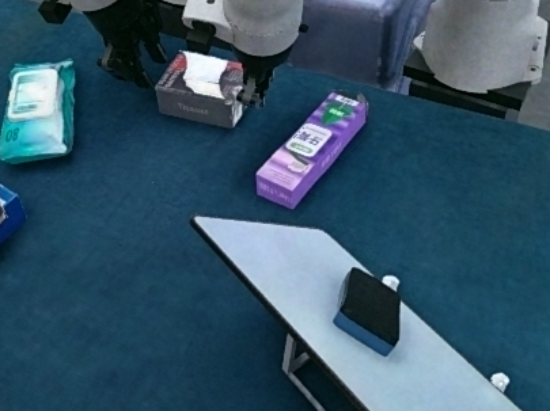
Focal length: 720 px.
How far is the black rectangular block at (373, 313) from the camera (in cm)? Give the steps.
Actual size ~ 6.4 cm
Edges: (339, 292), (400, 330)
Size in pixels = sqrt((400 - 339)**2 + (330 - 292)**2) = 72 px
Depth = focal length * actual size / size in pixels = 720 * 6.4 / 72 = 64.0 cm
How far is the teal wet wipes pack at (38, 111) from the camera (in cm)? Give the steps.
Actual size ~ 9.4 cm
Edges: (5, 111), (73, 111)
Size in pixels = 73 - 5 = 68 px
Depth = focal length * actual size / size in pixels = 720 * 9.4 / 68 = 99.5 cm
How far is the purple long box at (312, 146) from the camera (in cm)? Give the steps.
Actual size ~ 6.2 cm
Edges: (296, 132), (332, 164)
Size in pixels = sqrt((332 - 296)**2 + (164 - 132)**2) = 48 px
Depth = focal length * actual size / size in pixels = 720 * 6.2 / 48 = 93.0 cm
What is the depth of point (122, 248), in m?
0.862
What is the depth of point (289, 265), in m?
0.678
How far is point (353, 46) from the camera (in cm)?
122.3
